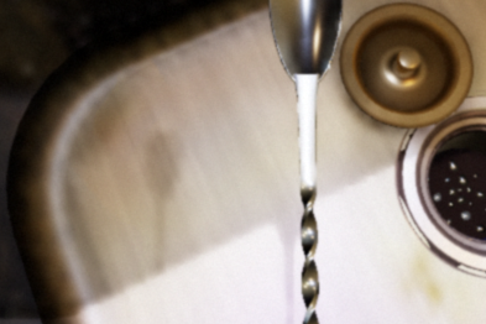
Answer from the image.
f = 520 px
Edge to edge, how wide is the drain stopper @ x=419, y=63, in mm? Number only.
82

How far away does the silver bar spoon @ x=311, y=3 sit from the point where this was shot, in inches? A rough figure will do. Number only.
6

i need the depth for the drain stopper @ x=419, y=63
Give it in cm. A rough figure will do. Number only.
32

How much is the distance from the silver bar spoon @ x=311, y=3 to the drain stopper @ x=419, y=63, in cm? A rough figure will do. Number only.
20

